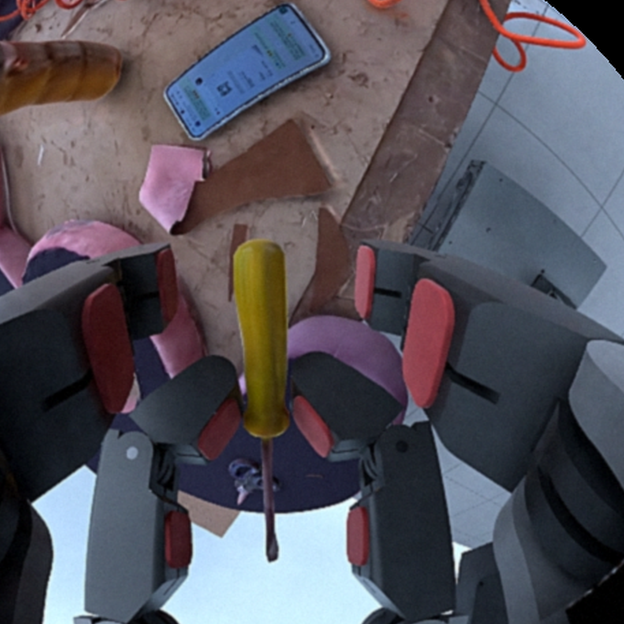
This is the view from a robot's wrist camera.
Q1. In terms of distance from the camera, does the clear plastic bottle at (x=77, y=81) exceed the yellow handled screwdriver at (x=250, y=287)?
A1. Yes

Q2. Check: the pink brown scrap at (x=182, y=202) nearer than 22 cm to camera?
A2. No

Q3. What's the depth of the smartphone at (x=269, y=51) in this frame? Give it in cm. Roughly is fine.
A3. 22

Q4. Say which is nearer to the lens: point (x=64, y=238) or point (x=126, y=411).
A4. point (x=64, y=238)

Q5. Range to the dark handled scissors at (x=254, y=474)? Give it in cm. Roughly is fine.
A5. 41

